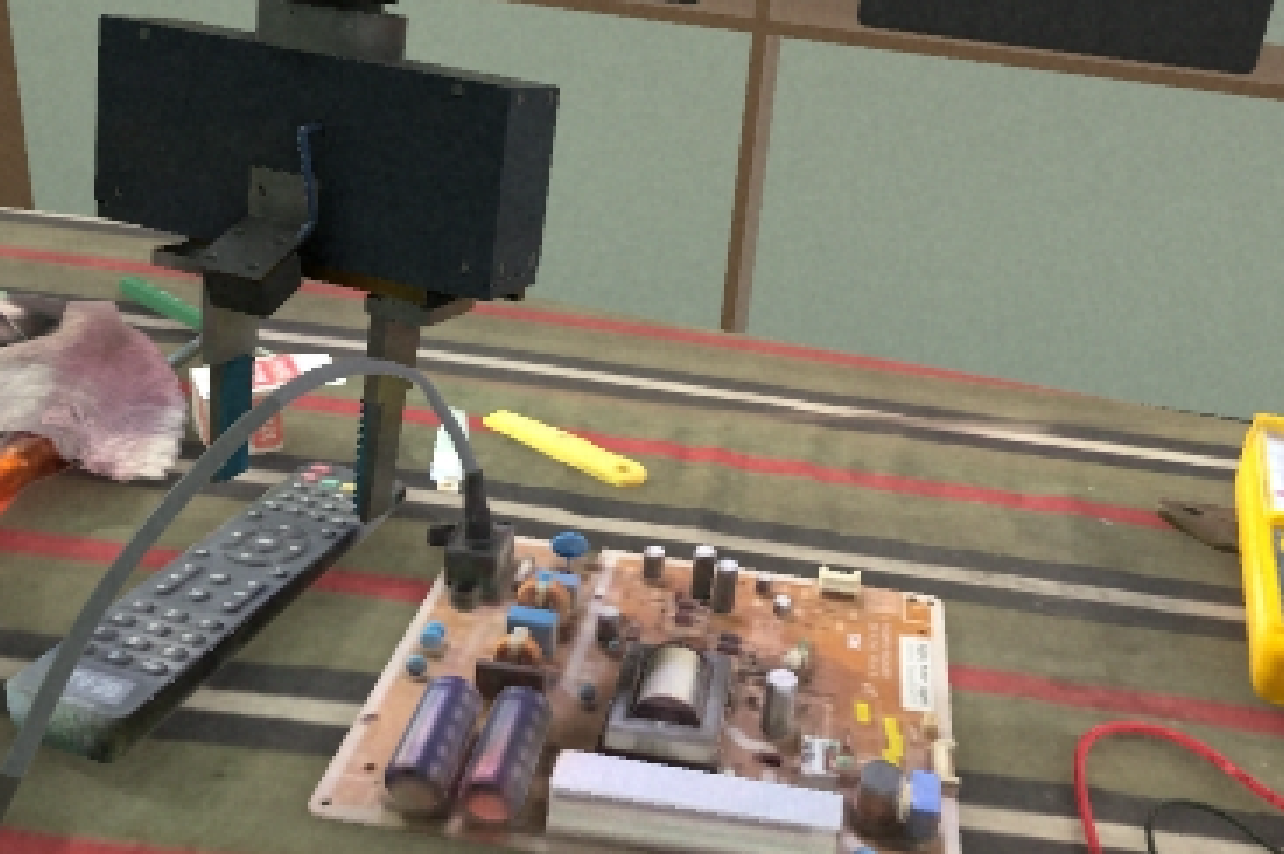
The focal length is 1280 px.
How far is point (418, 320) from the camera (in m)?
0.450
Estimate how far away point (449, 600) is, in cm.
47.9
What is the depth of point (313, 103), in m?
0.440
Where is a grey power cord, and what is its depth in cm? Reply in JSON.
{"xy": [173, 502], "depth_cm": 36.4}
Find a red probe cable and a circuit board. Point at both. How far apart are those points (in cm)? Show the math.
Red probe cable: pixel (1086, 740), depth: about 44.4 cm
Circuit board: pixel (635, 768), depth: about 38.2 cm
Difference in the image plane: about 15.2 cm
Depth difference = 44.4 - 38.2 = 6.2 cm
Straight-line distance = sqrt(difference in the image plane^2 + depth difference^2) = sqrt(15.2^2 + 6.2^2) = 16.4 cm
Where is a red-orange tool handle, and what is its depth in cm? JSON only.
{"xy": [12, 463], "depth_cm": 49.8}
